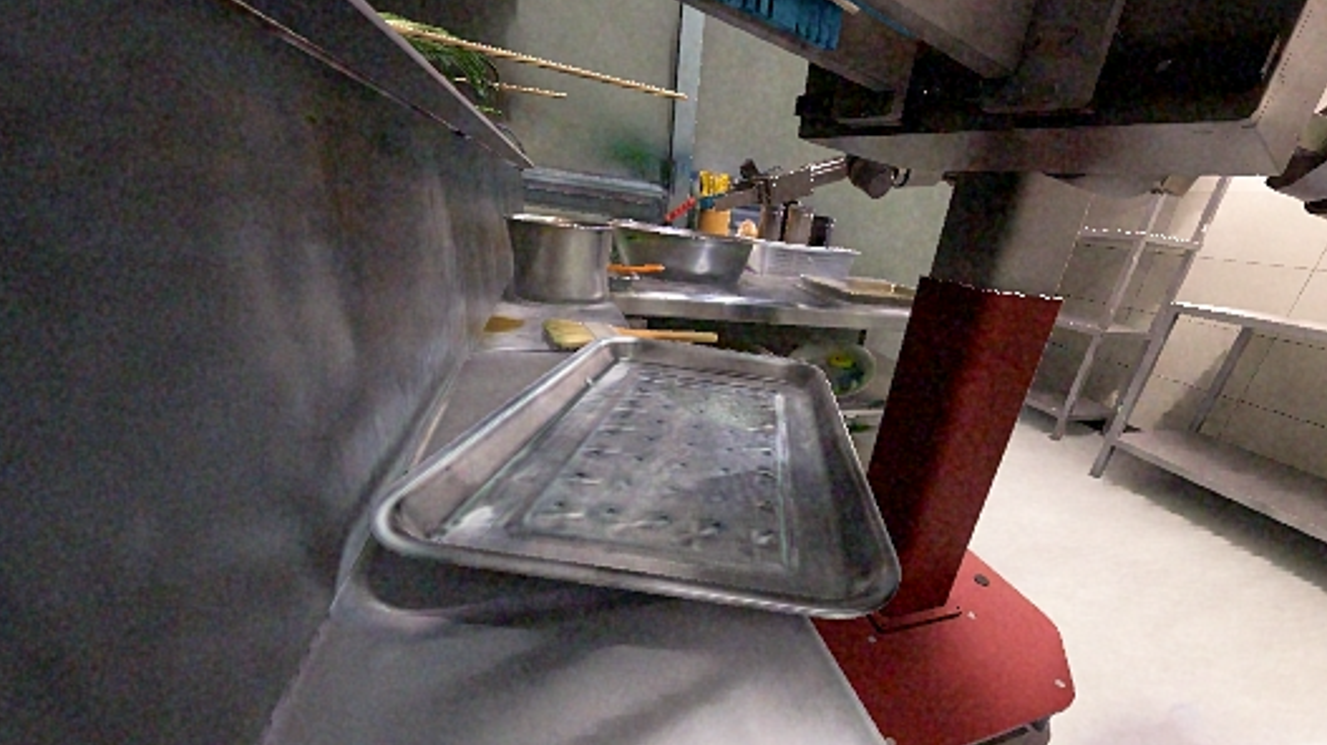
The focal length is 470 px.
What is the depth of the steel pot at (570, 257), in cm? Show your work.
True size ≈ 10.4 cm
Edges: (551, 304), (560, 219)
Size in pixels = √((560 − 551)² + (304 − 219)²) = 85 px
Distance = focal length × true size / size in pixels = 470 × 10.4 / 85 = 57.5 cm
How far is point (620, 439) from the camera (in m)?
0.28
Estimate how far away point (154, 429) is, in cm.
8.9
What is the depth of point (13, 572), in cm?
6.6
